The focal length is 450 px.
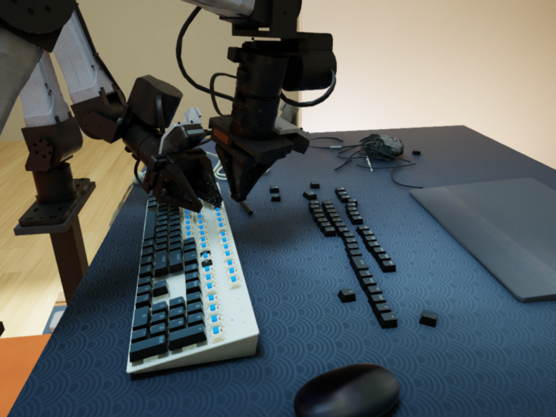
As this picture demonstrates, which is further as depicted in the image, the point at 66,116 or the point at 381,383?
the point at 66,116

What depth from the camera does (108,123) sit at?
708mm

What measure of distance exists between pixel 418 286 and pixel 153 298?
32.6 cm

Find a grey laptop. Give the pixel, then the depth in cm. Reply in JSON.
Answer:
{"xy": [500, 239], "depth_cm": 65.8}

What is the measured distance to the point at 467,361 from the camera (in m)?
0.448

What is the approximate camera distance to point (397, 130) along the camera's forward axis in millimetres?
1301

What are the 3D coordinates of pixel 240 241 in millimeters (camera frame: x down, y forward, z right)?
(51, 686, -57)

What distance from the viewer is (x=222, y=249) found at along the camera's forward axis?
1.927ft

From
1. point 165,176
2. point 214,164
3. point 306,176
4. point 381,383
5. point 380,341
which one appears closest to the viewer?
point 381,383

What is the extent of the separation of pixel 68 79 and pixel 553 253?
756mm

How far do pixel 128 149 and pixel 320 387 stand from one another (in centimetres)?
54.2

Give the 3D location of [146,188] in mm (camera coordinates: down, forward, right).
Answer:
(-31, 690, -202)

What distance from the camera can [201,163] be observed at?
27.78 inches

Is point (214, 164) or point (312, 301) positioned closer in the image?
point (312, 301)

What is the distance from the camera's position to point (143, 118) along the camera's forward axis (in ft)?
2.331

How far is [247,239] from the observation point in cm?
69.4

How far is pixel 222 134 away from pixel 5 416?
0.691 metres

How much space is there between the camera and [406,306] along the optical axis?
532 millimetres
